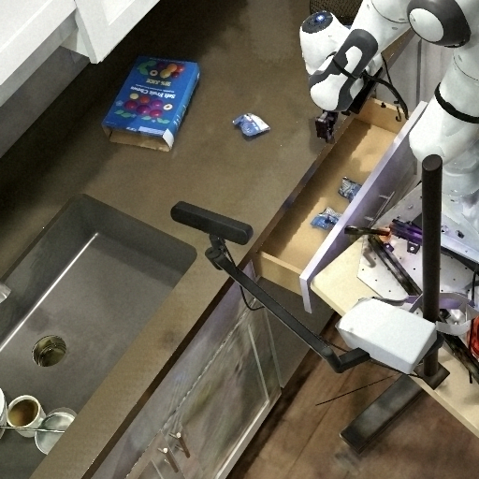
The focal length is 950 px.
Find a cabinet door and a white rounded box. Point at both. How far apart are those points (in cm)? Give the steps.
Cabinet door: pixel (204, 432), depth ≈ 245.5 cm
White rounded box: pixel (398, 345), depth ≈ 170.9 cm
Difference across the image ≈ 48.5 cm
Depth difference = 245.5 - 170.9 = 74.6 cm
Total distance = √(difference across the image² + depth difference²) = √(48.5² + 74.6²) = 89.0 cm
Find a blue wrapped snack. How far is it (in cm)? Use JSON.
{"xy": [247, 123], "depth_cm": 237.5}
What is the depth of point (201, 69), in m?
2.533
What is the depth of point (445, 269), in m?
2.127
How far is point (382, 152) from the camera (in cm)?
250.4
